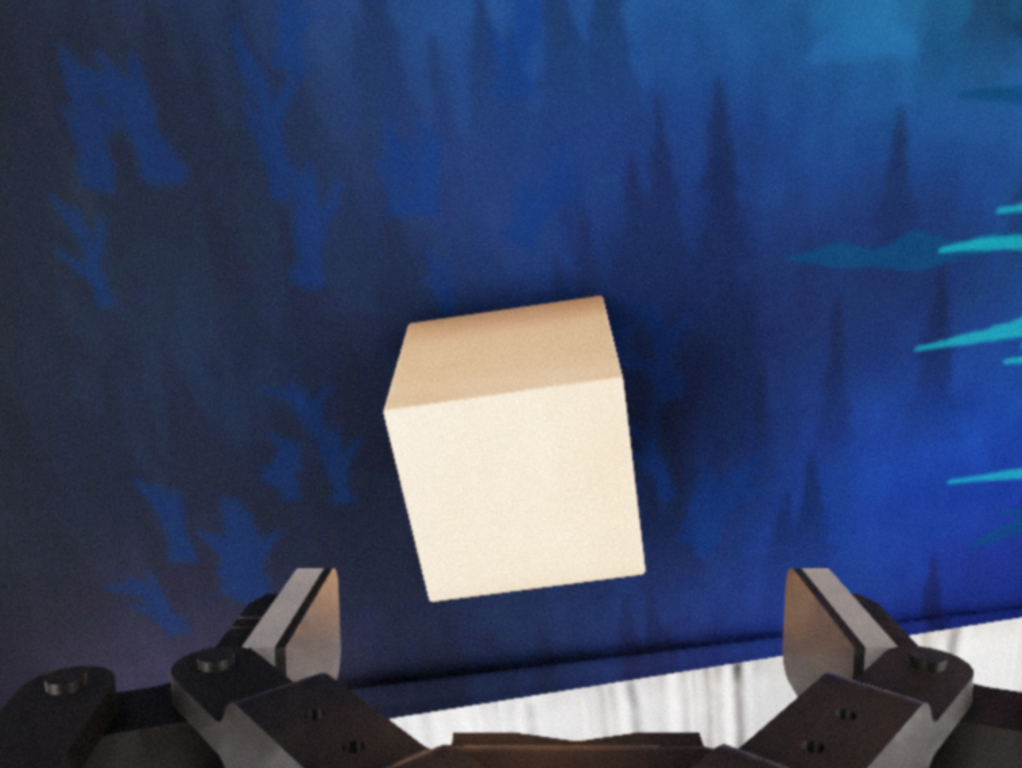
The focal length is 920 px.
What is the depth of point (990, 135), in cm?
26.0
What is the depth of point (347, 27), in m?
0.245
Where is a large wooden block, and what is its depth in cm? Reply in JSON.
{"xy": [527, 467], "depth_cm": 23.5}
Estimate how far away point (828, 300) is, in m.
0.280
